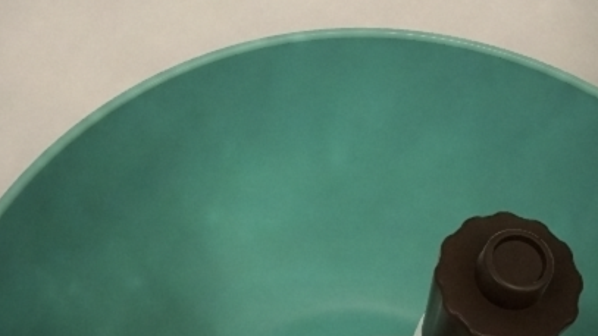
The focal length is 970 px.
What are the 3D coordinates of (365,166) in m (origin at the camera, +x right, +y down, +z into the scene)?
(0.016, 0.000, 0.241)

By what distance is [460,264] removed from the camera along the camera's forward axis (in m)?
0.124

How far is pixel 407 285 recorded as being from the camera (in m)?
0.251

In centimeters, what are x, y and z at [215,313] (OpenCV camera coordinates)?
(-2.1, 3.6, 24.4)

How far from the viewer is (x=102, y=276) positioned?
0.223m

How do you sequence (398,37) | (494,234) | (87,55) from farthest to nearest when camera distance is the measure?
(87,55)
(398,37)
(494,234)

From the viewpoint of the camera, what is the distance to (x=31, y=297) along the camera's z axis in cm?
20.5

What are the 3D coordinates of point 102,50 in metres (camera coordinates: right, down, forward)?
(-0.059, -0.035, 0.291)

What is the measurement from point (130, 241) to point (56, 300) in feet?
0.074

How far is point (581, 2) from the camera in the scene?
30.9 centimetres

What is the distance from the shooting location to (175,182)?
227 mm

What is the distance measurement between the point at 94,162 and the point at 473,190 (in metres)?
0.093

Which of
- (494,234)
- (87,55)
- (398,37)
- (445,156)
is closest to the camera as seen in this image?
(494,234)

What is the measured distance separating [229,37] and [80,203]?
10.3 centimetres

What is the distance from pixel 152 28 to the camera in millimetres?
296

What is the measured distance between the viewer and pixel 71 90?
28.4 cm

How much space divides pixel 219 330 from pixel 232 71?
7.0 centimetres

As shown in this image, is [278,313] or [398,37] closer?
[398,37]

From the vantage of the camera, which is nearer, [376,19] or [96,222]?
[96,222]

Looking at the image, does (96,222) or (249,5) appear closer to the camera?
(96,222)

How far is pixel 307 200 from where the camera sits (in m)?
0.245

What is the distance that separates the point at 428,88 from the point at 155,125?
0.063 meters

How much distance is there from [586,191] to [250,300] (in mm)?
86
